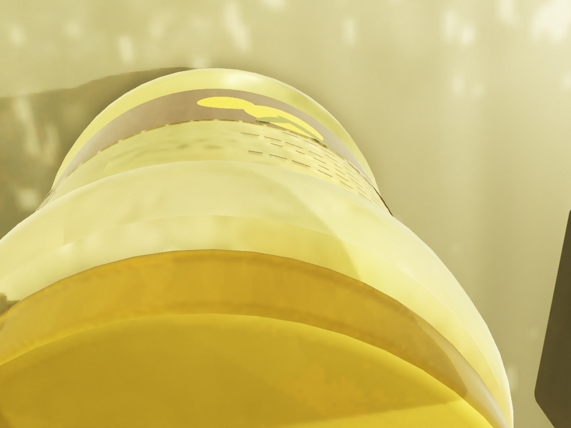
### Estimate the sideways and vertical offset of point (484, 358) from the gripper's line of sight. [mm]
42mm to the right, 23mm down.

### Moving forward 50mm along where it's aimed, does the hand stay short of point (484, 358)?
Nope.

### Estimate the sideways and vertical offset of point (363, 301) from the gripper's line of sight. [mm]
20mm to the right, 7mm down.

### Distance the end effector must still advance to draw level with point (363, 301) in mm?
14mm.

